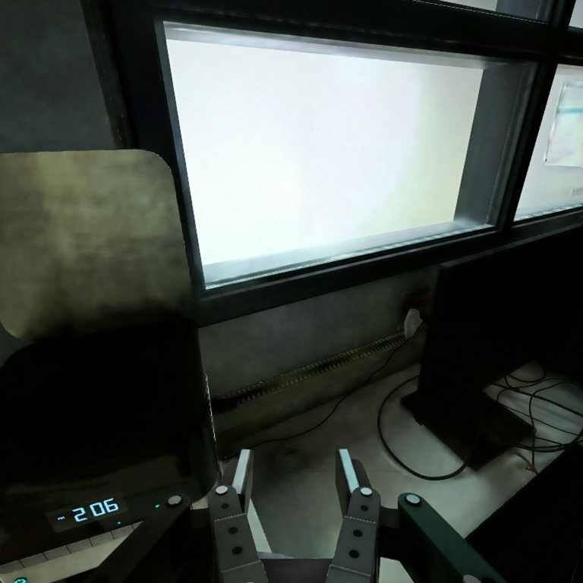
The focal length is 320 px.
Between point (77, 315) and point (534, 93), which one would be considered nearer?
point (77, 315)

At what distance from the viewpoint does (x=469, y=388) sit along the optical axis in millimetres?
674

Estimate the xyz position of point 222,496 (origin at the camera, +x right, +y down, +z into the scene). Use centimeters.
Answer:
(-3.0, 8.8, 13.7)

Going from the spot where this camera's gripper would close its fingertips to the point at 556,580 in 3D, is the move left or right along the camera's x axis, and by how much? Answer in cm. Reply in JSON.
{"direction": "right", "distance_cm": 43.9}

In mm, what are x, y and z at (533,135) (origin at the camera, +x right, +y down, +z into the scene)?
(692, -446, 913)

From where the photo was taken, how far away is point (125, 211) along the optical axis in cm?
34.2

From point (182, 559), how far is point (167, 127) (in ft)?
1.767

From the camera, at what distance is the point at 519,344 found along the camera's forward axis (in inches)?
28.21

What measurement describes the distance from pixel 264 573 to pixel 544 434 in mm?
1015

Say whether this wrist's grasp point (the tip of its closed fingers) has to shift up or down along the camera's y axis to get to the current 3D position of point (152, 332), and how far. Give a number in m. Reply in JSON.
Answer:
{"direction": "up", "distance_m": 0.047}

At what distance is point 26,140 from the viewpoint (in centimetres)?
36.5

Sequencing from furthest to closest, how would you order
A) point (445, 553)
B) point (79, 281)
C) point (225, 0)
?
point (225, 0) → point (79, 281) → point (445, 553)

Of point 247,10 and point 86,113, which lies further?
point 247,10

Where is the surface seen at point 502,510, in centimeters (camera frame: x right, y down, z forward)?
(41.4, 42.9, 62.6)

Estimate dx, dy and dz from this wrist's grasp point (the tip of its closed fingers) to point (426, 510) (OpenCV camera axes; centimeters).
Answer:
(5.3, -1.2, -5.7)

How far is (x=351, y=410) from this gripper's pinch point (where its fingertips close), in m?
0.769

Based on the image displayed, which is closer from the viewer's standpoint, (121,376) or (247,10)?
(121,376)

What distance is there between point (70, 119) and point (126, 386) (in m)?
0.318

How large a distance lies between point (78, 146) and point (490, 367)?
822mm

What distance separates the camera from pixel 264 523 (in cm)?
64.0

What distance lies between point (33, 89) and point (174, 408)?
1.244 feet

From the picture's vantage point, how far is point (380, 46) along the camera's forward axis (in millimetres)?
634

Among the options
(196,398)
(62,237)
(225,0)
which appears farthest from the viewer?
(225,0)

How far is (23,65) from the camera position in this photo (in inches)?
13.44

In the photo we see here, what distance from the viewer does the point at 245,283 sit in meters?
0.683

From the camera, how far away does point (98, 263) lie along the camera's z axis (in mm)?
354

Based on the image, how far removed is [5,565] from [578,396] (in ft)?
4.127
